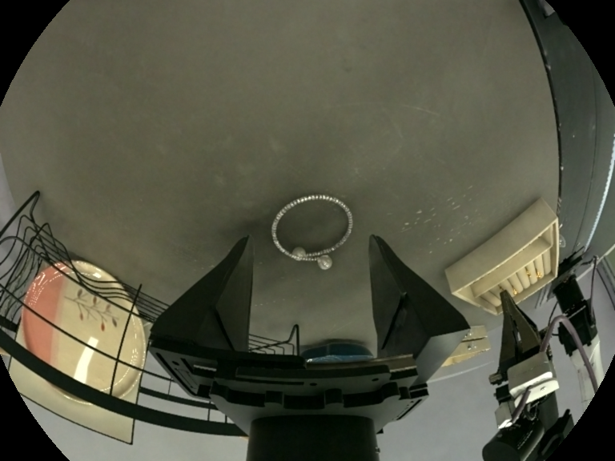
Q1. to point at the beige jewelry tray at pixel (473, 270) how must the gripper move in left right and up down
1) 6.3 in right, then 1.4 in down
2) 6.3 in right, then 1.4 in up
3) 6.3 in left, then 1.4 in down
4) 6.3 in left, then 1.4 in up
A1. 1

Q2. you're the gripper. is the surface at (510, 236) less than 4 in from your fingertips?
1) No
2) Yes
A2. 1

Q3. how much further does the gripper need to advance to be level with the silver bracelet at pixel (322, 261)
A3. 0.7 in

Q4. gripper axis vs the surface at (235, 179): inside 1.3 in?
1) Yes
2) No
A4. 2

Q5. How far forward along the gripper's pointing direction does the beige jewelry tray at pixel (473, 270) sit relative to the gripper's fingertips?
A5. 0.7 in

Q6. What left/right and up/down correction puts the silver bracelet at pixel (322, 261) dead ahead of the jaws?
A6. 0.3 in right, then 0.7 in down

